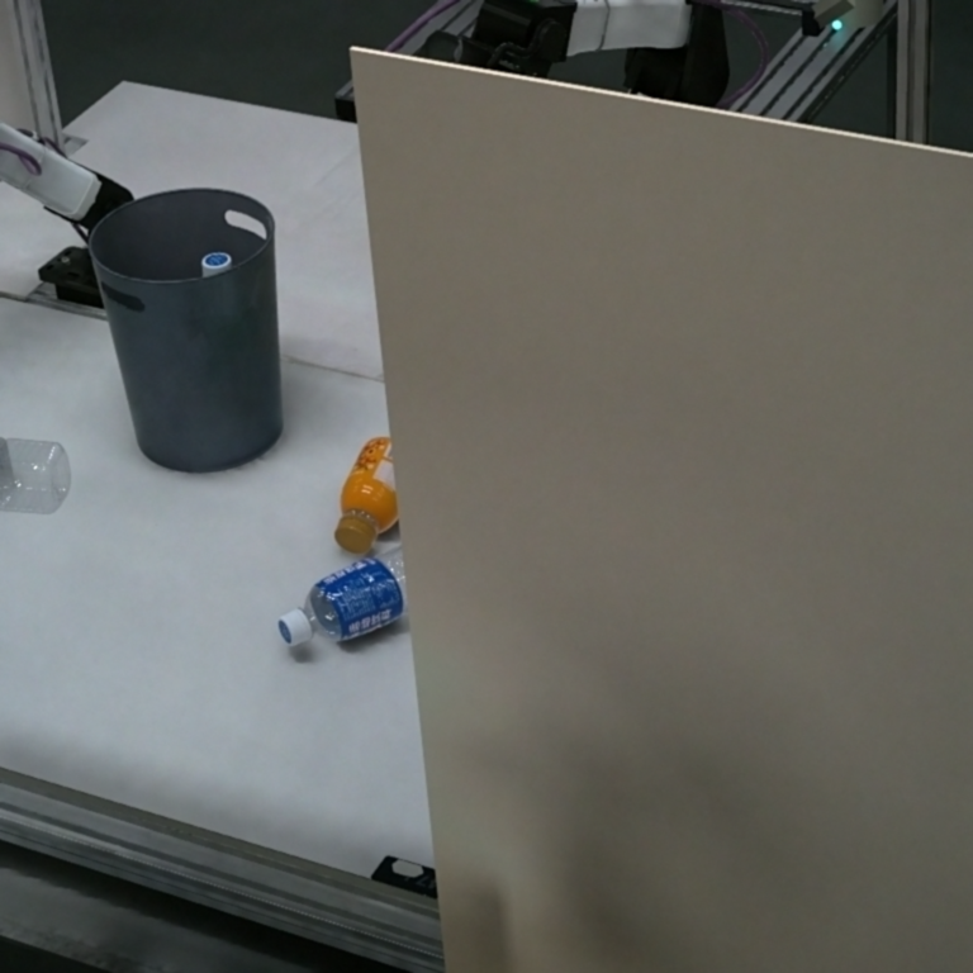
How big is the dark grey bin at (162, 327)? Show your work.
Actual size ≈ 30.0 cm
Opposite edges: (179, 188), (193, 472)
Size in pixels = √((193 - 179)² + (472 - 188)²) = 284 px
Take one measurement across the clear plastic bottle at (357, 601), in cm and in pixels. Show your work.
Actual size ≈ 6.6 cm
Opposite edges: (343, 567), (370, 630)
Size in pixels = √((370 - 343)² + (630 - 567)²) = 69 px
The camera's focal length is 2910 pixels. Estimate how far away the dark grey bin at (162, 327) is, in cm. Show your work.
Depth = focal length × actual size / size in pixels = 2910 × 30.0 / 284 = 307.4 cm
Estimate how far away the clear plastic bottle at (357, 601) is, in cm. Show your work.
Depth = focal length × actual size / size in pixels = 2910 × 6.6 / 69 = 278.3 cm
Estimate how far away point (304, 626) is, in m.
2.776
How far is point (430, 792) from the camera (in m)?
2.212
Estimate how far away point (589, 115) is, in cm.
179.5
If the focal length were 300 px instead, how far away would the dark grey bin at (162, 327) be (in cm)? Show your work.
Depth = focal length × actual size / size in pixels = 300 × 30.0 / 284 = 31.7 cm
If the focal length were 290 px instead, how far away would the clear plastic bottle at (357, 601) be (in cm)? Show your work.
Depth = focal length × actual size / size in pixels = 290 × 6.6 / 69 = 27.7 cm
